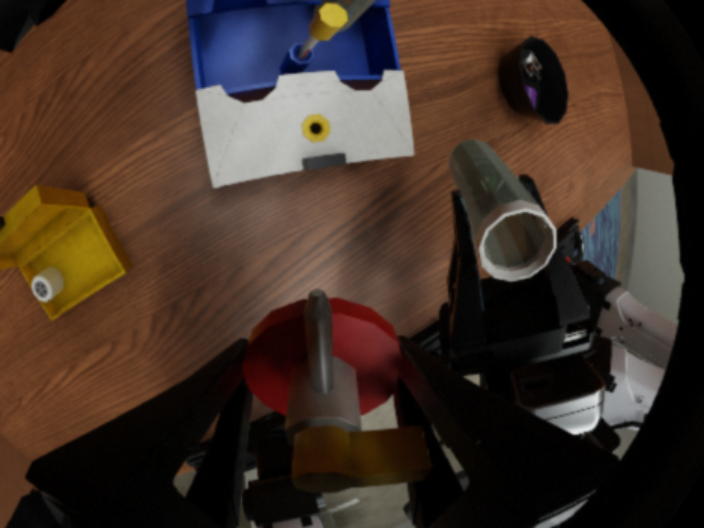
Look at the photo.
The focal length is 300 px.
- Forward gap along the tool axis between gripper tips and the test tube at <510, 236> in mm? Answer in a sentence.
- Projected onto the approach axis, the distance from the fingertips to the test tube at <510, 236> comes to 58 millimetres.
- Forward gap along the tool axis between gripper tips and the short white cylinder at <50, 279> in mm? Answer in a sentence.
- Projected onto the approach axis, the distance from the fingertips to the short white cylinder at <50, 279> comes to 109 millimetres.
- Forward gap along the tool axis between gripper tips and the yellow-knobbed rod in mm? Answer in a sentence.
- Projected onto the approach axis, the distance from the fingertips to the yellow-knobbed rod comes to 105 millimetres.
- Sideways and up-down adjustment to point the claw at the test tube at <510, 236> in mm? Answer in a sentence.
- The lateral and vertical move bringing the gripper in line with the test tube at <510, 236> is 104 millimetres to the right and 24 millimetres up.
- How far left or right should I steer the arm to line up with the short white cylinder at <50, 279> in mm? Answer in a sentence.
- The left-right offset of the short white cylinder at <50, 279> with respect to the end effector is 277 millimetres to the left.
- Tell me the up/down offset of the yellow-knobbed rod relative to the end effector's line of sight in the wrist image. (Unit: mm) Answer in a sentence.
- The vertical component of the yellow-knobbed rod's offset from the gripper axis, in the wrist image, is 144 millimetres up.
